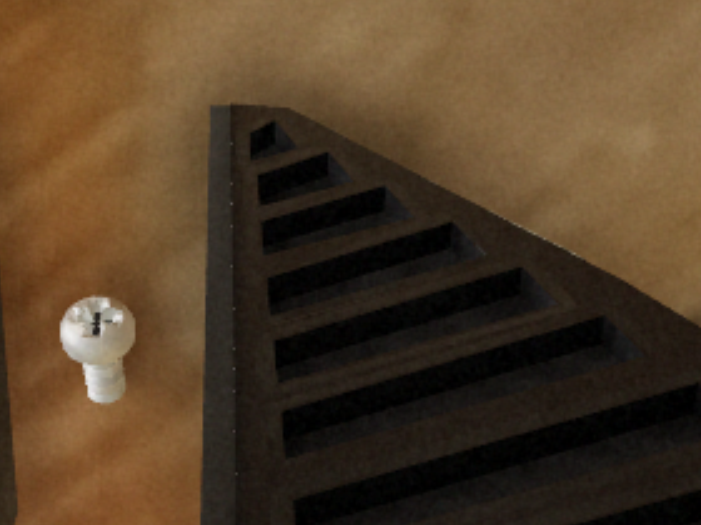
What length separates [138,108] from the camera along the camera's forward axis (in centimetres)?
8.6

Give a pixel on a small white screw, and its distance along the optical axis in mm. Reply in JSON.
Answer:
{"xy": [106, 341], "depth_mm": 87}

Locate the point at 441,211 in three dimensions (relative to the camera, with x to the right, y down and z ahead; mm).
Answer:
(4, -2, 60)

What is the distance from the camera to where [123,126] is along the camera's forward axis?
8.7 cm

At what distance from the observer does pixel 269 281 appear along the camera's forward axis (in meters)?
0.054

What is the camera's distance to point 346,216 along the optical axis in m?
0.062

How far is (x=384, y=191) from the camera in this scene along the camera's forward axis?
63mm

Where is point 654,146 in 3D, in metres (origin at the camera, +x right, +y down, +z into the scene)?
(0.020, -0.008, 0.090)

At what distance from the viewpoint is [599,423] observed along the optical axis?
0.047 metres

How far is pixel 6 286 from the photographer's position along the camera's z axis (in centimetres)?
9.1

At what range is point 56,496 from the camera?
98 mm
